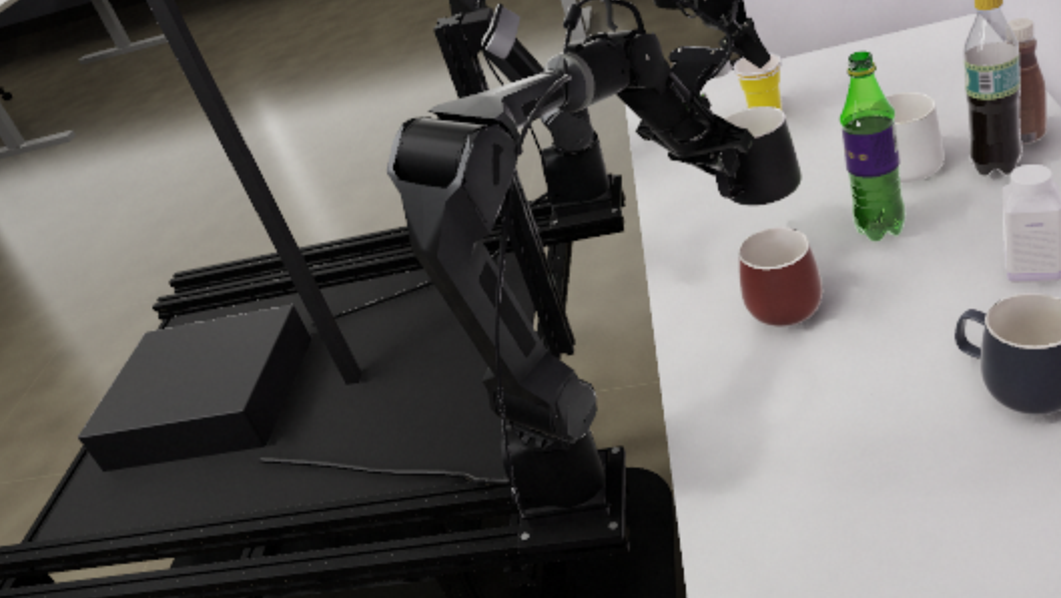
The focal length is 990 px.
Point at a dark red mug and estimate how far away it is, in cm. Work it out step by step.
Position in the image: (797, 281)
Edges: (766, 228), (790, 324)
Size in pixels = √((790 − 766)² + (324 − 228)²) = 99 px
Actual size ≈ 11.6 cm
Distance from the camera = focal length × actual size / size in pixels = 990 × 11.6 / 99 = 116.0 cm
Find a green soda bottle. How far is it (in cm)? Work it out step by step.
Position in the image: (867, 105)
Edges: (858, 52), (882, 238)
Size in pixels = √((882 − 858)² + (238 − 52)²) = 188 px
Actual size ≈ 23.3 cm
Distance from the camera = focal length × actual size / size in pixels = 990 × 23.3 / 188 = 122.7 cm
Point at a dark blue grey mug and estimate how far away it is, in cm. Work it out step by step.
Position in the image: (1037, 334)
Edges: (1007, 297), (1044, 415)
Size in pixels = √((1044 − 1007)² + (415 − 297)²) = 124 px
Actual size ≈ 11.4 cm
Distance from the camera = focal length × actual size / size in pixels = 990 × 11.4 / 124 = 91.0 cm
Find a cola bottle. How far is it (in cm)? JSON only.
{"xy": [999, 149], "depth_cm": 123.2}
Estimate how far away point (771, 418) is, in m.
1.032
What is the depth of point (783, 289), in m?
1.102
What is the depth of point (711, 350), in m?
1.146
